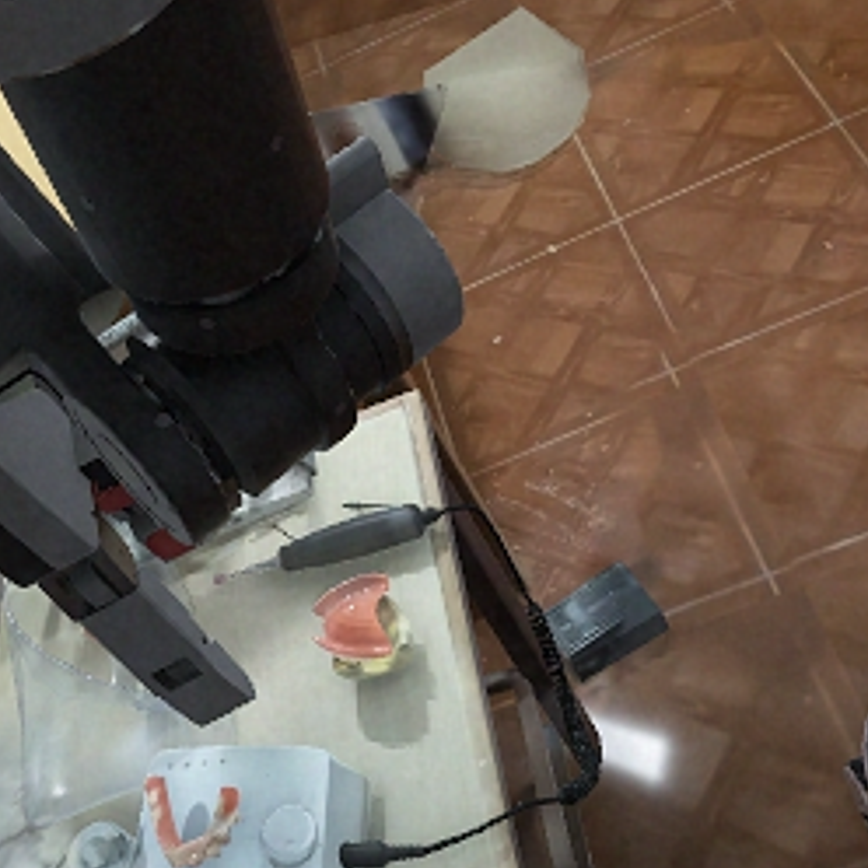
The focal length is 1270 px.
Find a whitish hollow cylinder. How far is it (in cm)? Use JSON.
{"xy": [92, 862], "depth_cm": 77.0}
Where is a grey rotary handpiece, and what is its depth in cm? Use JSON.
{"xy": [400, 523], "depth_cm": 89.5}
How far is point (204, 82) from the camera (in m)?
0.337
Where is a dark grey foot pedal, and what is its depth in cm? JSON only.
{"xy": [614, 628], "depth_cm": 150.3}
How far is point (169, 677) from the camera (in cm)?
68.0
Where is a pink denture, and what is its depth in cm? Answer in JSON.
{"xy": [197, 852], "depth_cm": 72.4}
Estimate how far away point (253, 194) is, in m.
0.369
